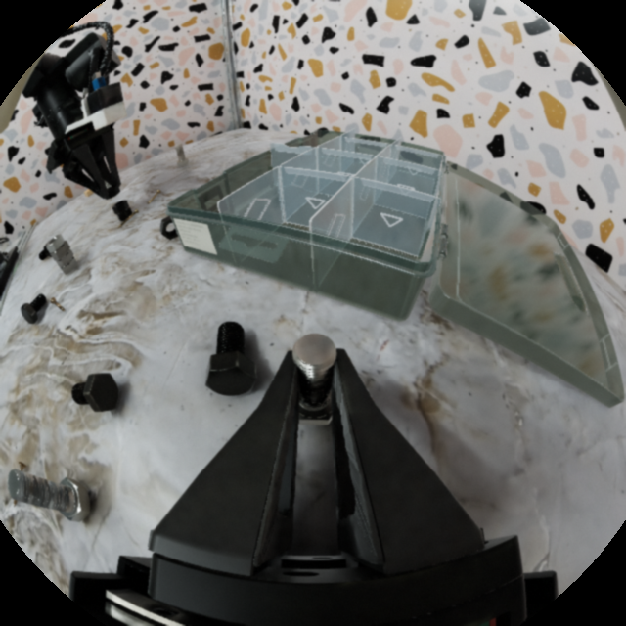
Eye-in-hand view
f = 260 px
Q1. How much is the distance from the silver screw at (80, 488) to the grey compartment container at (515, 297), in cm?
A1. About 30 cm.

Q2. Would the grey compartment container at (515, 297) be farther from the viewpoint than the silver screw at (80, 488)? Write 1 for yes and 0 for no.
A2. 1

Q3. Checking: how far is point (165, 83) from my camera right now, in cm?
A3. About 46 cm.

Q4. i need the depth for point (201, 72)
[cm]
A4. About 50 cm.

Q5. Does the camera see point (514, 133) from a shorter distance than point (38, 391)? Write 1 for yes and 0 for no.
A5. 0

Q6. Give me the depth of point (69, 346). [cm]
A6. About 14 cm.

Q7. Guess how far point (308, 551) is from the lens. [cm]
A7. About 8 cm.

